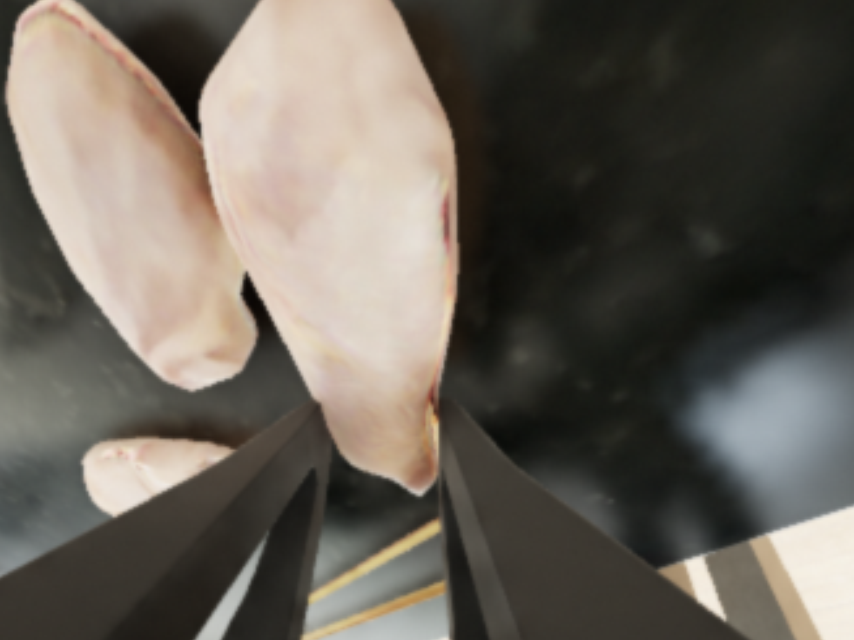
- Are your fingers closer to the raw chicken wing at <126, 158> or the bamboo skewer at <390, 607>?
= raw chicken wing
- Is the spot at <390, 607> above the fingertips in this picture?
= no
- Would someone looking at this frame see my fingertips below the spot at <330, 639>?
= no
